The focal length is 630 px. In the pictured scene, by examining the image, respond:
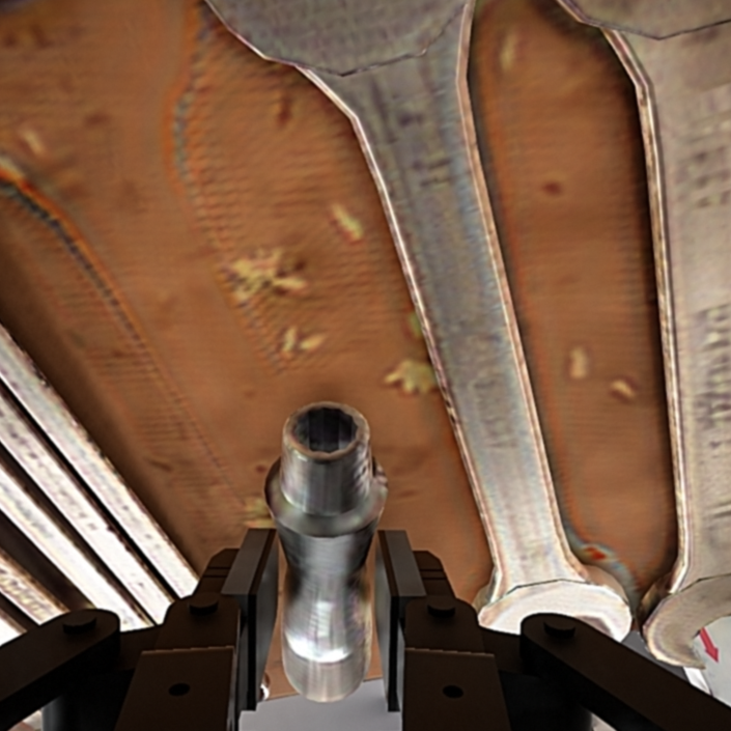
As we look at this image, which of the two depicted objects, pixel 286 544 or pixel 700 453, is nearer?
pixel 286 544

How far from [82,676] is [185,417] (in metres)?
0.071

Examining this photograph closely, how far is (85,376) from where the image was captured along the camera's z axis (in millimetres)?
149

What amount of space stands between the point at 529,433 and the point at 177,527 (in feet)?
0.325

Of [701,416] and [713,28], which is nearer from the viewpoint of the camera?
[713,28]

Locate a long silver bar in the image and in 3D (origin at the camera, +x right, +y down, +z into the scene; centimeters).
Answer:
(46,539), at (-8.4, 4.6, 16.5)

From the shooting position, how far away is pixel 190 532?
0.577 ft

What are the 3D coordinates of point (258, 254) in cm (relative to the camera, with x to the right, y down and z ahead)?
(-2.3, -2.4, 13.3)

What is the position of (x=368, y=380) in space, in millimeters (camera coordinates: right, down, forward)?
(1, 3, 150)

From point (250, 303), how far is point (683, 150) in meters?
0.091

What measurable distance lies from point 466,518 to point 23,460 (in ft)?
0.375

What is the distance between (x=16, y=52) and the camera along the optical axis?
0.112m

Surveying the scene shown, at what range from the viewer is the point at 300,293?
13.8 cm

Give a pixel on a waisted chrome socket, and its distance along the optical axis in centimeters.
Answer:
(326,643), 14.9 centimeters

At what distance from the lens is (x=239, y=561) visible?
0.127 meters

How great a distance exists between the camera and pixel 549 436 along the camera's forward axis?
159mm

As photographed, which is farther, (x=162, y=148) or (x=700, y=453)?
(x=700, y=453)

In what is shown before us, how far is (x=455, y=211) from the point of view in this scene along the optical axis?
12.2cm

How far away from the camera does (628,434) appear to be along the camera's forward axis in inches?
6.26
